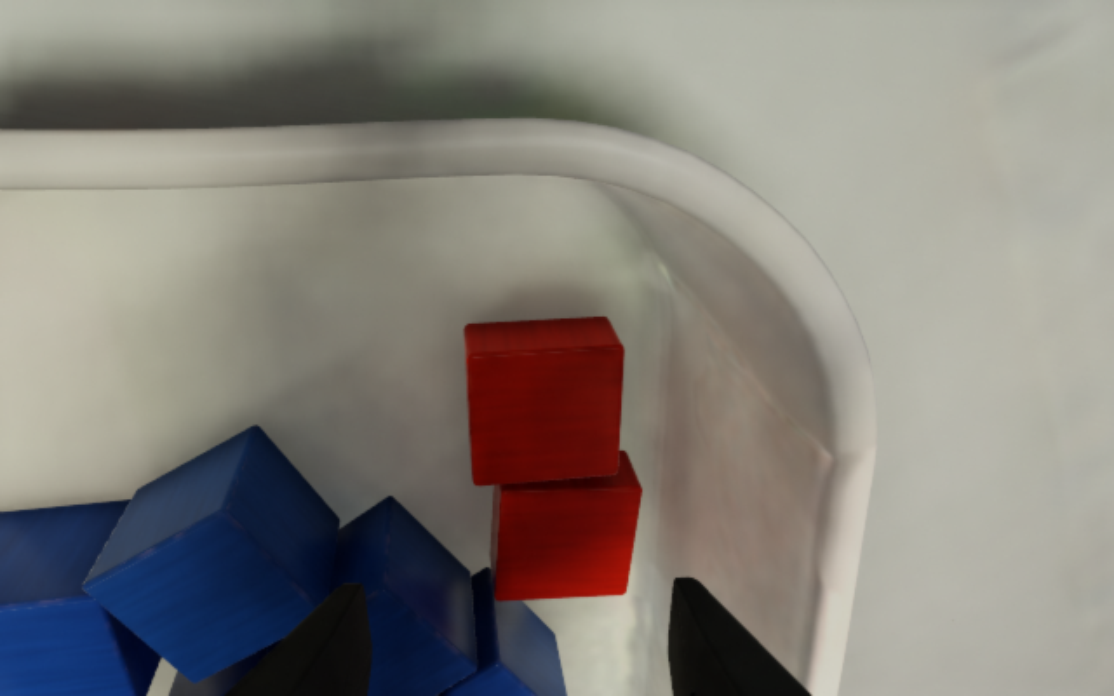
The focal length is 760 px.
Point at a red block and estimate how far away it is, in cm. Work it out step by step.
Pixel: (524, 368)
Edge pixels: (542, 320), (551, 479)
Span in the image = sqrt((551 - 542)^2 + (479 - 320)^2) = 159 px
Physical span: about 3.4 cm
Distance = focal length * physical span / span in the image = 760 * 3.4 / 159 = 16.3 cm
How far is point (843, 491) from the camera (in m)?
0.12
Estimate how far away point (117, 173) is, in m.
0.08
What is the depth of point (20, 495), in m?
0.16
